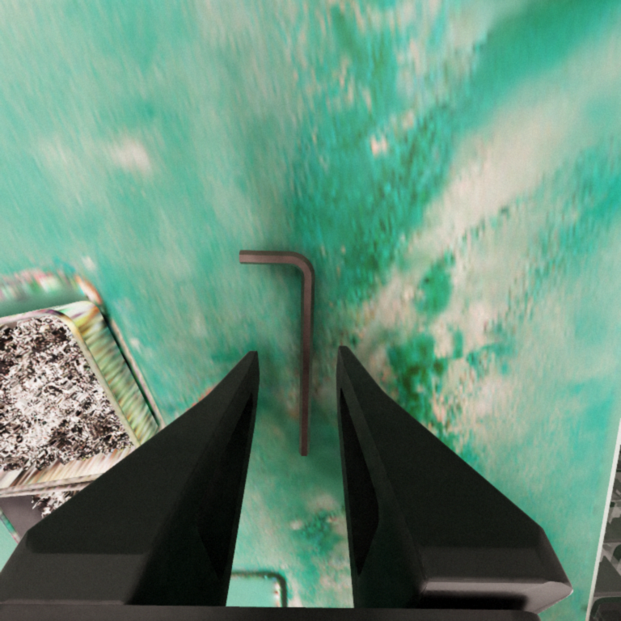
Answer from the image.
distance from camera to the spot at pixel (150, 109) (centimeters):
11
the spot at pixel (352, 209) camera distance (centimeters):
12
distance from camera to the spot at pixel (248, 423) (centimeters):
10
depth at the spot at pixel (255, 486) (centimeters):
17
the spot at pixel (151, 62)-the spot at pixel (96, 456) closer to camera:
spot at pixel (151, 62)
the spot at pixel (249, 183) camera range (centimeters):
12
